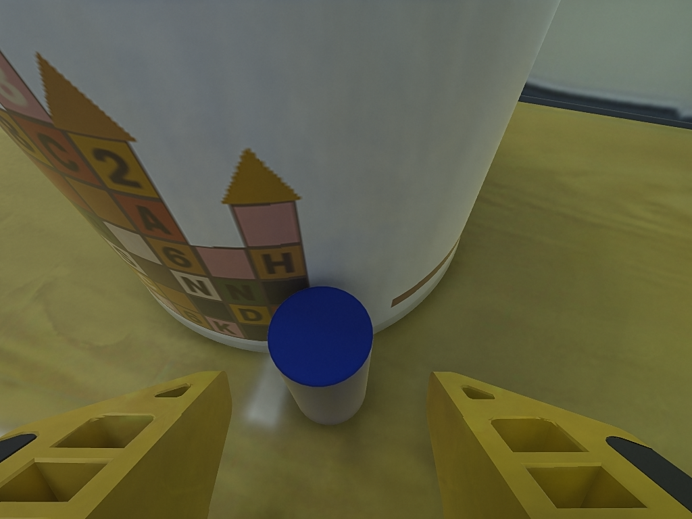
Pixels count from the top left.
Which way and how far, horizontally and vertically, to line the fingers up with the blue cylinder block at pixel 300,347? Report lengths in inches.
left: 0.3 in, then up: 0.1 in
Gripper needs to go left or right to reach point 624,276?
right
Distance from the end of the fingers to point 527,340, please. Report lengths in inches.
4.2 in
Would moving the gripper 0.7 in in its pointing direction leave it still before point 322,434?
yes
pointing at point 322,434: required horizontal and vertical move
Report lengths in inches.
left: 0.2 in, then down: 2.1 in
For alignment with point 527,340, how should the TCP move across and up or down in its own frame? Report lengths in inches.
right: 3.2 in, then down: 1.4 in
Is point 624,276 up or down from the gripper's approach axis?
down
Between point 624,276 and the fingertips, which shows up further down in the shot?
the fingertips
